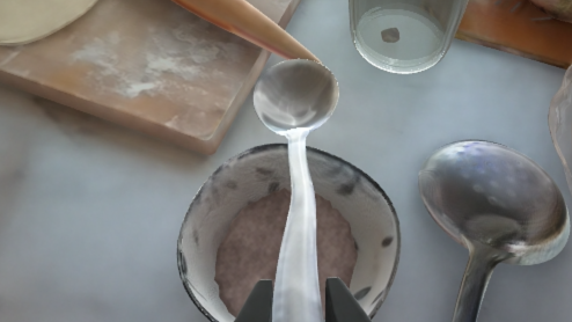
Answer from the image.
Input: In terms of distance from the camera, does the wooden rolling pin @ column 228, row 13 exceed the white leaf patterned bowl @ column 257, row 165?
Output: Yes
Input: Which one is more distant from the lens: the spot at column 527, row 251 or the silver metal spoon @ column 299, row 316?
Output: The spot at column 527, row 251 is further away.
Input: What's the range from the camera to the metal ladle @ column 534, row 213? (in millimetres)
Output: The metal ladle @ column 534, row 213 sits about 288 mm away.
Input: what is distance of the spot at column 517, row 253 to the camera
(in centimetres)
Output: 28.6 cm or so.
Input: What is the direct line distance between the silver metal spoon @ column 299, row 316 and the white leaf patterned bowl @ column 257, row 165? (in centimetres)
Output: I'd say 20.3 cm.
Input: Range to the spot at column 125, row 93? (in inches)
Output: About 14.0 in.
